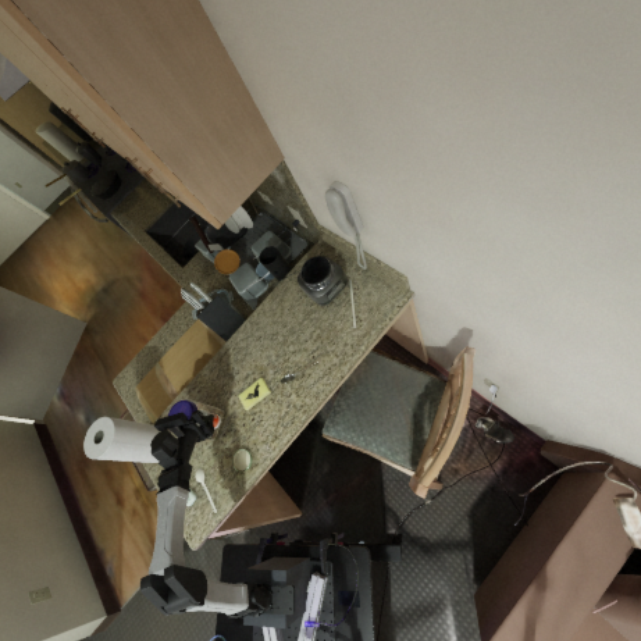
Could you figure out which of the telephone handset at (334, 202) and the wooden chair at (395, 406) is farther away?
The wooden chair

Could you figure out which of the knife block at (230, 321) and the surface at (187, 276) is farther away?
The surface at (187, 276)

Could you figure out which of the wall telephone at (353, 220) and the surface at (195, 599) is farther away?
The wall telephone at (353, 220)

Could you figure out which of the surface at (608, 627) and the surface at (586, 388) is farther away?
The surface at (608, 627)

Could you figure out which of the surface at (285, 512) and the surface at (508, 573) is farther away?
The surface at (285, 512)

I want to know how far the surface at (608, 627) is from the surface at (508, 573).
0.30 m

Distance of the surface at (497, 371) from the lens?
1.43 m

